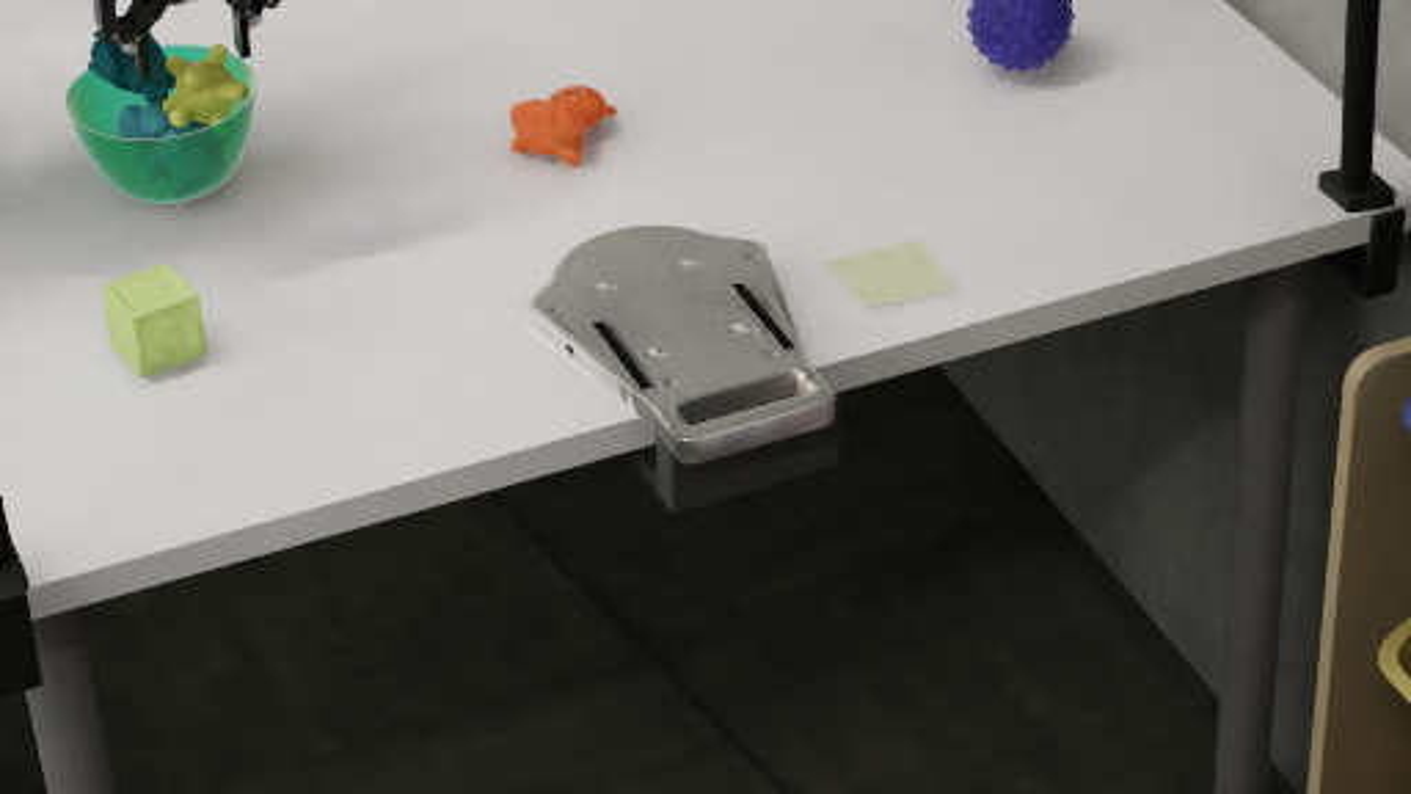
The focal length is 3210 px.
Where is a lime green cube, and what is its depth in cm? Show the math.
Position in the image: (133, 312)
Edge pixels: (137, 273), (171, 366)
Size in pixels = √((171 − 137)² + (366 − 273)²) = 99 px
Real size ≈ 7.4 cm
Depth = focal length × real size / size in pixels = 3210 × 7.4 / 99 = 239.9 cm
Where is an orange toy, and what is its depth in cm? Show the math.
Position in the image: (541, 128)
Edge pixels: (510, 109), (592, 129)
Size in pixels = √((592 − 510)² + (129 − 109)²) = 84 px
Real size ≈ 6.9 cm
Depth = focal length × real size / size in pixels = 3210 × 6.9 / 84 = 263.7 cm
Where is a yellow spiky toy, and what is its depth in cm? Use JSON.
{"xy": [219, 92], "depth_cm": 250.5}
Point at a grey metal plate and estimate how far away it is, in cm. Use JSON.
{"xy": [723, 398], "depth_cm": 228.2}
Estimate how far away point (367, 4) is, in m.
2.818
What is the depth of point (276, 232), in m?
2.515
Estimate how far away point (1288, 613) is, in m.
2.947
